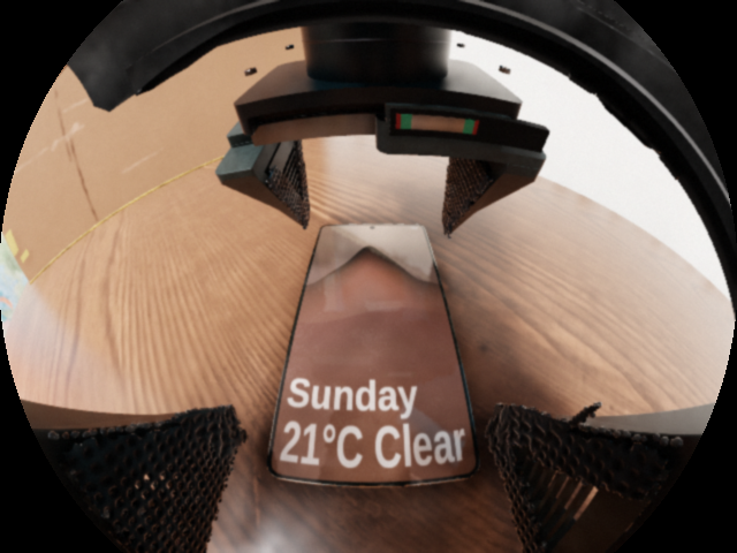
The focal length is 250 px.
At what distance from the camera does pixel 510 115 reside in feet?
0.22

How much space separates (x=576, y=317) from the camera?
125 millimetres

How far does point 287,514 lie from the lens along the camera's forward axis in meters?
0.06

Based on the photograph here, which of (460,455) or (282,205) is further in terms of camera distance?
(282,205)

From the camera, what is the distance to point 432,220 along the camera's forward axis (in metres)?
0.21

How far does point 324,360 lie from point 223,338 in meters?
0.06

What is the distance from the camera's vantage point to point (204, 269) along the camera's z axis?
16.5 centimetres

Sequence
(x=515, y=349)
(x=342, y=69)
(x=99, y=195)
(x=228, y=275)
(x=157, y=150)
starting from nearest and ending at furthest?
(x=342, y=69) < (x=515, y=349) < (x=228, y=275) < (x=99, y=195) < (x=157, y=150)

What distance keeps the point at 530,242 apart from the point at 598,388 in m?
0.14

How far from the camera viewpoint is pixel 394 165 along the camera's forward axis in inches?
12.88

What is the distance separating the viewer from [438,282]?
0.453ft

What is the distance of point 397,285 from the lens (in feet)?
0.45

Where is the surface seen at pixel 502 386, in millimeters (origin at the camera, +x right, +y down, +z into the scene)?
(62, 51, 99)

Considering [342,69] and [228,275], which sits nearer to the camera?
[342,69]

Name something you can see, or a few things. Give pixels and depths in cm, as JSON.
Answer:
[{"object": "phone", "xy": [363, 301], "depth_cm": 12.9}]

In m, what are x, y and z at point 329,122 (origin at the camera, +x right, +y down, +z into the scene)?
(-0.014, -0.056, 0.080)

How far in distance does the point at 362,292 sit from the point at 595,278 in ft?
0.64

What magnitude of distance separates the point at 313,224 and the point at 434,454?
18.4cm
